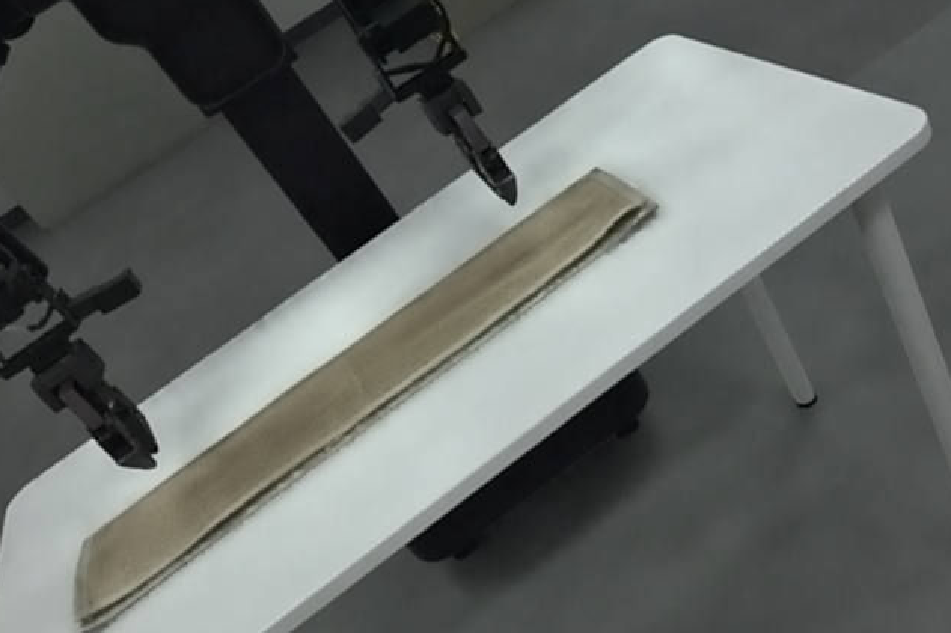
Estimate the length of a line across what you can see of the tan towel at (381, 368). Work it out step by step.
True size ≈ 79.4 cm
Edge pixels: (74, 597), (631, 183)
Size in the image = sqrt((631 - 74)^2 + (597 - 183)^2) = 694 px
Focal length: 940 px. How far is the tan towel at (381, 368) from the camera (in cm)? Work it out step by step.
Depth = focal length * true size / size in the image = 940 * 79.4 / 694 = 107.5 cm
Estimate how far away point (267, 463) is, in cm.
107.7
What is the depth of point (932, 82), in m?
2.419
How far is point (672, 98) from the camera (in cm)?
130.9
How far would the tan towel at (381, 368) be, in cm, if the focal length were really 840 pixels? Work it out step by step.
Depth = focal length * true size / size in the image = 840 * 79.4 / 694 = 96.1 cm
